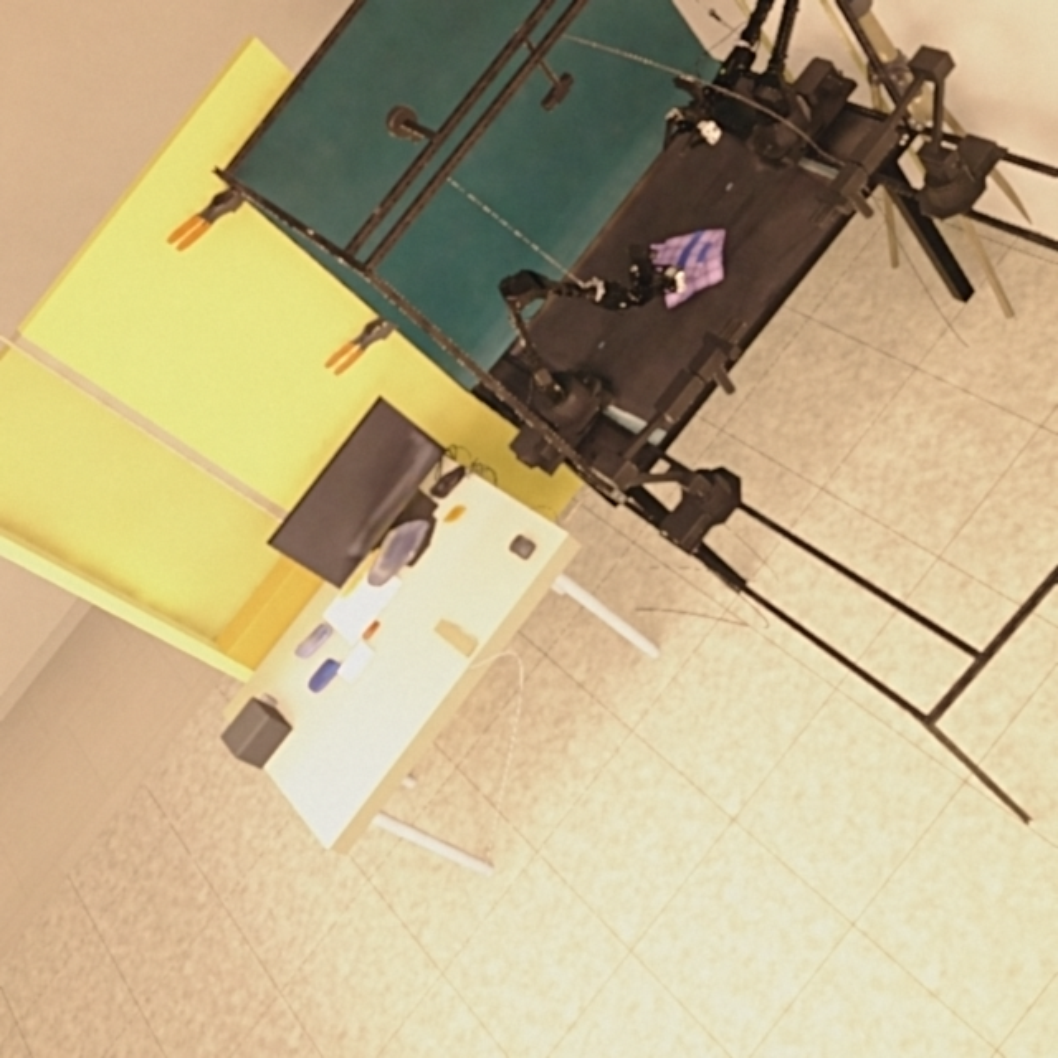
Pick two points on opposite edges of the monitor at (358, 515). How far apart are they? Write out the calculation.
Actual size: about 49.8 cm
Endpoints: (314, 574), (424, 430)
Size in pixels = sqrt((424 - 314)^2 + (574 - 430)^2) = 181 px
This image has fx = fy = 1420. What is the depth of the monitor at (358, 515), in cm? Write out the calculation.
Depth = focal length * actual size / size in pixels = 1420 * 49.8 / 181 = 390.7 cm
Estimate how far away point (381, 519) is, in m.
3.961
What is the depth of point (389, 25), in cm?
346.4
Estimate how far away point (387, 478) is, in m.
3.909
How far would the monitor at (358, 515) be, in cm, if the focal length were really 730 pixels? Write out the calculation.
Depth = focal length * actual size / size in pixels = 730 * 49.8 / 181 = 200.9 cm
